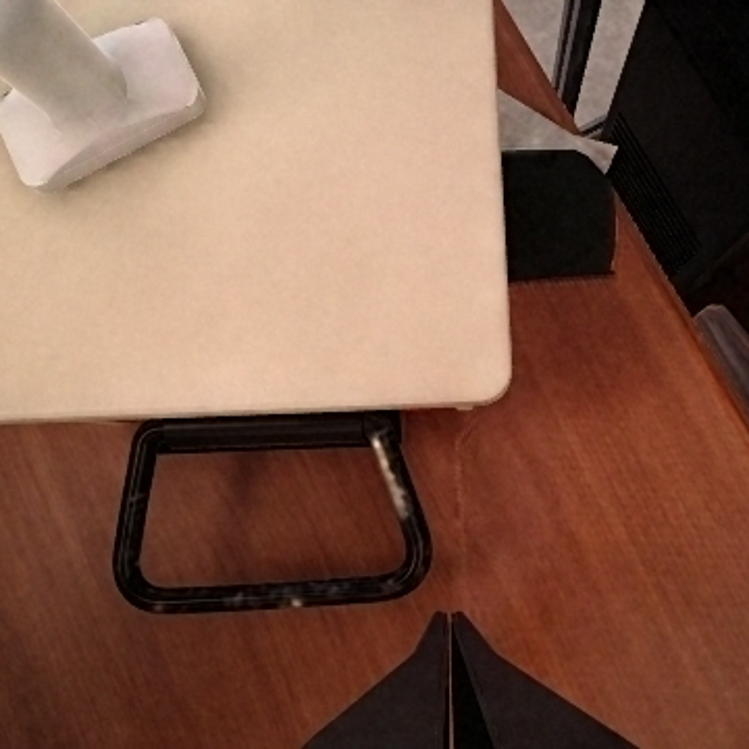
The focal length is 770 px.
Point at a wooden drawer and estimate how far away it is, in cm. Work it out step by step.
Location: (363, 427)
Endpoints: (119, 518), (422, 506)
Size in the image = sqrt((422 - 119)^2 + (518 - 506)^2) = 303 px
True size ≈ 9.4 cm
Distance from the camera = focal length * true size / size in the image = 770 * 9.4 / 303 = 23.9 cm
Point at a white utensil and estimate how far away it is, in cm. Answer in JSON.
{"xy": [144, 80], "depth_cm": 18.3}
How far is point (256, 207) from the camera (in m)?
0.187
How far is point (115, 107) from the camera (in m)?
0.179
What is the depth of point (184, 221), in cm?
18.8
